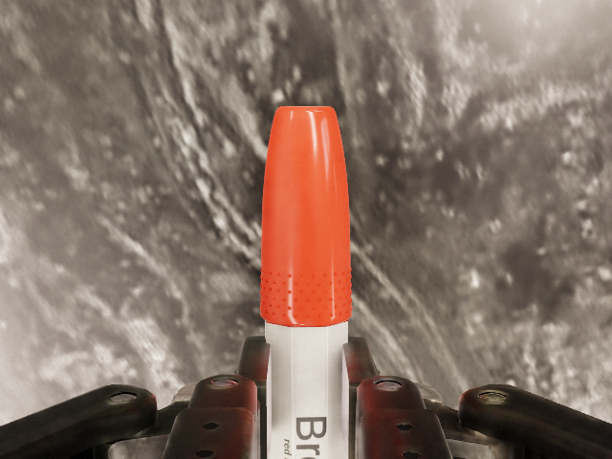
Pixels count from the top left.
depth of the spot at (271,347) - 0.165 m
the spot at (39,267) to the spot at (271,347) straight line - 0.084 m
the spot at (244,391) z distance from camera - 0.124 m
